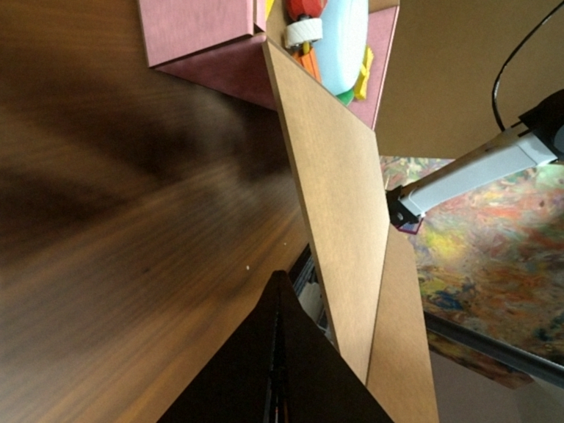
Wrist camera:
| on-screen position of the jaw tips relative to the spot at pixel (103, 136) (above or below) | below |
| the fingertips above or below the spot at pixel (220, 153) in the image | below |
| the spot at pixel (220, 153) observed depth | 5.5 in |
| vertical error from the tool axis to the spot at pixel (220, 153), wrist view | 2.3 in up |
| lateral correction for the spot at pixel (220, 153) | 1.8 in left |
